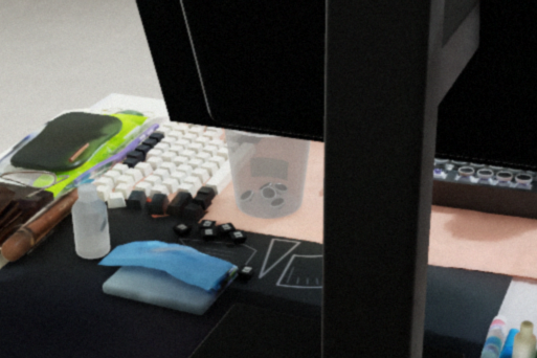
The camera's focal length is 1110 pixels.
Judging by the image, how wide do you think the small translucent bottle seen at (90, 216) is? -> 3 cm
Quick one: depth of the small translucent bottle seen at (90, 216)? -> 104 cm
